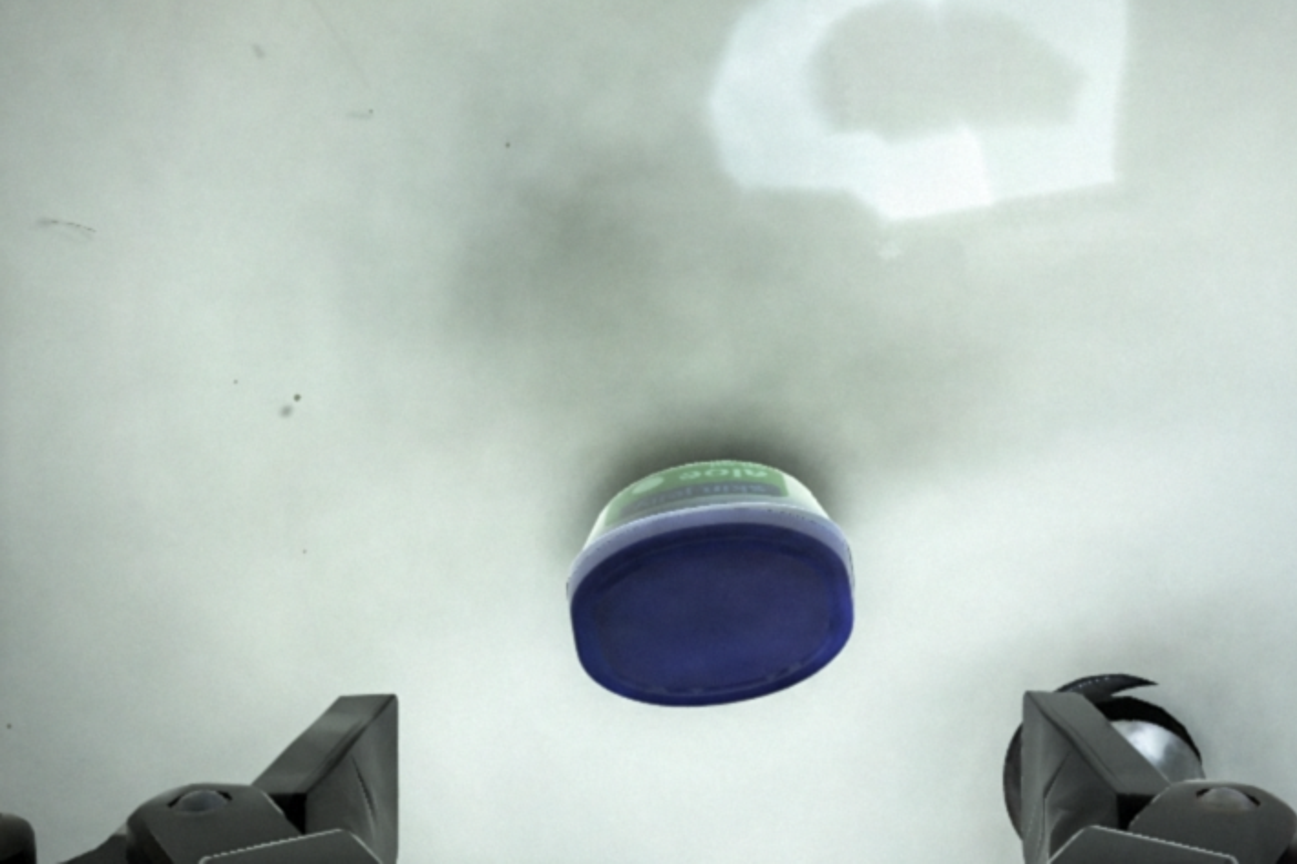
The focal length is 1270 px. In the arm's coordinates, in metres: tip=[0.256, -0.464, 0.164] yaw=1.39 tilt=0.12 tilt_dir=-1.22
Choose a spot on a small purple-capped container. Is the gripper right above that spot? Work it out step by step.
Small purple-capped container: pixel (737, 543)
Spot straight below the gripper: (747, 603)
Gap right in the image ≈ -0.002 m
Gap up in the image ≈ 0.012 m
Image right, in the arm's axes = (cos(yaw), sin(yaw)) = (cos(1.39), sin(1.39)) = (0.180, 0.984)
Image up, in the arm's axes = (-sin(yaw), cos(yaw)) = (-0.984, 0.180)
Move = gap right × image right + gap up × image up = -0.002 × (0.180, 0.984) + 0.012 × (-0.984, 0.180) = (-0.012, 0.000) m
Target = tip + move = (0.256, -0.464) + (-0.012, 0.000) = (0.244, -0.464) m
Distance to move = √((-0.012)² + 0.000²) = 0.012 m
Lined up (within 0.02 m)? 0.012 < 0.02, so yes
